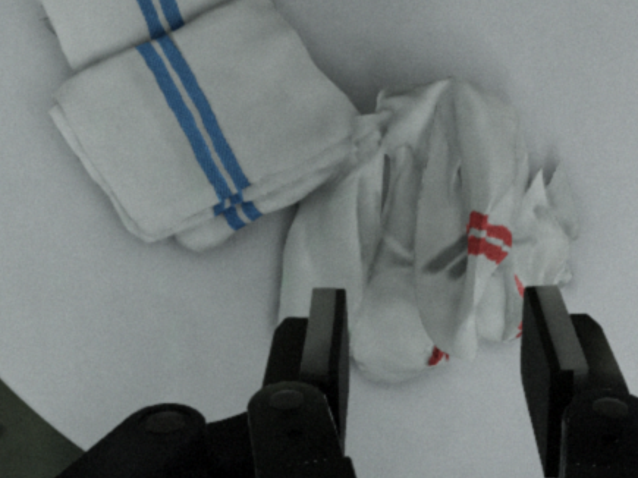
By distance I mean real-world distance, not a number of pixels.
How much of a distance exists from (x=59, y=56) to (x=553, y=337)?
61.2 cm

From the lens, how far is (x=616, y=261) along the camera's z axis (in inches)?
27.77

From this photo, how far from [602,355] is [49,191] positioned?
0.596 metres

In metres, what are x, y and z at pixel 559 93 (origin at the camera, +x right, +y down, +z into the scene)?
(0.186, -0.113, 0.709)

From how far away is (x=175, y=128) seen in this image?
2.153ft

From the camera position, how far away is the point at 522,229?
0.660m

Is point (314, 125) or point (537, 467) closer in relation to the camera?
point (314, 125)

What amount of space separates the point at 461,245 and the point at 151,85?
239 mm

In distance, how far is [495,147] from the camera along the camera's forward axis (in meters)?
0.586

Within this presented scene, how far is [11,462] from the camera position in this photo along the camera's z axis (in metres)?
1.427

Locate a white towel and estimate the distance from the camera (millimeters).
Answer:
(459,197), 640 millimeters

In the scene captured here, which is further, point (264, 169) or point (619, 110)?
point (619, 110)

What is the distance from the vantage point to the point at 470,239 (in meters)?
0.588

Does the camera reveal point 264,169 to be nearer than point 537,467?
Yes

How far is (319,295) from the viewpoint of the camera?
180 mm

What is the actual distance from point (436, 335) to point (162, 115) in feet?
0.793

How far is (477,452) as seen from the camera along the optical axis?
700 millimetres

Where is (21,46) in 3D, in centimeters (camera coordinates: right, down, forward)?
(-21.7, -14.2, 70.6)
